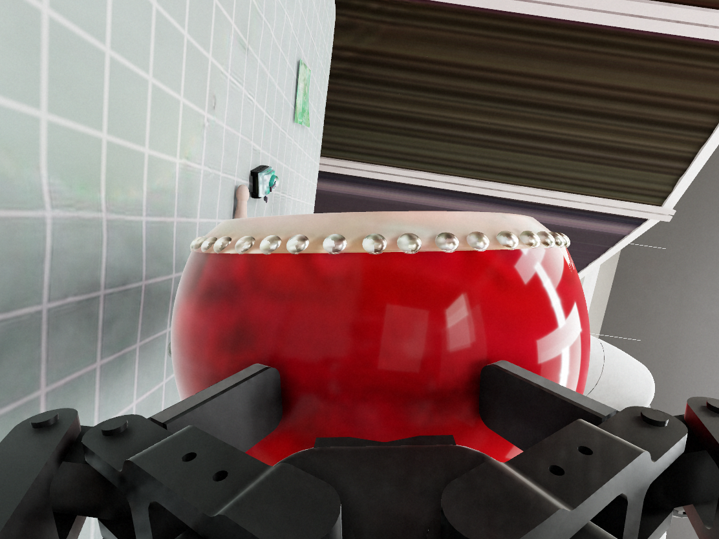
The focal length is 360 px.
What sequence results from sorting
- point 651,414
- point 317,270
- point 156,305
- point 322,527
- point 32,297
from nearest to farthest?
1. point 322,527
2. point 651,414
3. point 317,270
4. point 32,297
5. point 156,305

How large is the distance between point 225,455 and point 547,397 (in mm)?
81

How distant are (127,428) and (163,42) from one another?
0.27 meters

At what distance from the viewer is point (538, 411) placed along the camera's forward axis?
98 mm

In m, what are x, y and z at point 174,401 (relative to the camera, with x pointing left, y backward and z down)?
(0.169, -0.336, 0.120)

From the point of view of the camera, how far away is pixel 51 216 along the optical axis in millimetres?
186

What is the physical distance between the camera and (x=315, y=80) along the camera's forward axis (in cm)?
71.5

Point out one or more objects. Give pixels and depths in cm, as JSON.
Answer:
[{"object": "green small packet", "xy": [304, 86], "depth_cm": 61.2}, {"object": "green toy tank", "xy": [262, 181], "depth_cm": 44.4}]

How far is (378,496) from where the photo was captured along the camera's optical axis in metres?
0.06

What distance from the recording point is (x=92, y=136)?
208 millimetres

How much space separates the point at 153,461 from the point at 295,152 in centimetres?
63.0

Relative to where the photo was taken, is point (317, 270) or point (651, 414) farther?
point (317, 270)

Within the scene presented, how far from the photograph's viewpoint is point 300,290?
0.12 metres

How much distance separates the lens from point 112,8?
210 millimetres

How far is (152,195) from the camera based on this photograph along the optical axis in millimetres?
266

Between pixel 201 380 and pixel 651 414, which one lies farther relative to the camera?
pixel 201 380

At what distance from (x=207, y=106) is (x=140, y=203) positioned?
122 mm

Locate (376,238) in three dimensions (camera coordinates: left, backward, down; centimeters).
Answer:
(-0.6, -12.4, -1.0)
